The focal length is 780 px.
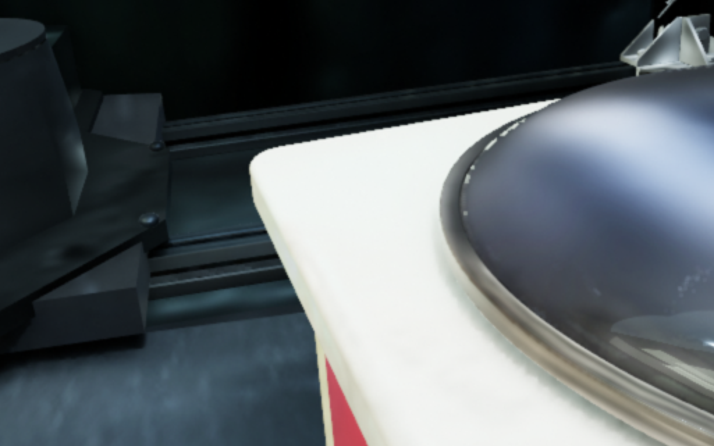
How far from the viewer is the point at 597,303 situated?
0.081 m

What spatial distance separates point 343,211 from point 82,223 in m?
0.217

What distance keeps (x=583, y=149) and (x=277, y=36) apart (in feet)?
1.298

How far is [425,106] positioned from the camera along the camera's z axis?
49.1 cm

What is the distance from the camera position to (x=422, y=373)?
0.085m

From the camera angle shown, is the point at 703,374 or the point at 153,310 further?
the point at 153,310

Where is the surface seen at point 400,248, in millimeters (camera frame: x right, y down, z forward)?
(6, 3, 111)

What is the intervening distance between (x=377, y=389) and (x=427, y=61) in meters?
0.437

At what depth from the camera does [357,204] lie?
0.410 feet

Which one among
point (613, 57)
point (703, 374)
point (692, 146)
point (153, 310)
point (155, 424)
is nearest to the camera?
point (703, 374)

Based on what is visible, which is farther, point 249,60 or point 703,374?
point 249,60

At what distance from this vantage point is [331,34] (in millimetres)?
480

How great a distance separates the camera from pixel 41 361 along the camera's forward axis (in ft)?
0.923

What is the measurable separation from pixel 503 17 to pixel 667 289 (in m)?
0.446

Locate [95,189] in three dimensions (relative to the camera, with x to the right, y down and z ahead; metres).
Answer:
(-0.118, -0.015, 0.341)

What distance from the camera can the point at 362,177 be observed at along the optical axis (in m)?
0.135

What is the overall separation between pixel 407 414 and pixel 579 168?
4.0 centimetres

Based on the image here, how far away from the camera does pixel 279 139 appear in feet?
1.571

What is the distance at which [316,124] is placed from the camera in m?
0.486

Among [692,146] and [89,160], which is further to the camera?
[89,160]

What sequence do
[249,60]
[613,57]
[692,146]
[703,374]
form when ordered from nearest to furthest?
1. [703,374]
2. [692,146]
3. [249,60]
4. [613,57]

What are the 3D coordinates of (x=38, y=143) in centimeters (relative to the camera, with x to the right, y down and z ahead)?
(-12.6, -3.1, 29.5)

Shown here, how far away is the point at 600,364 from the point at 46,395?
0.764 ft
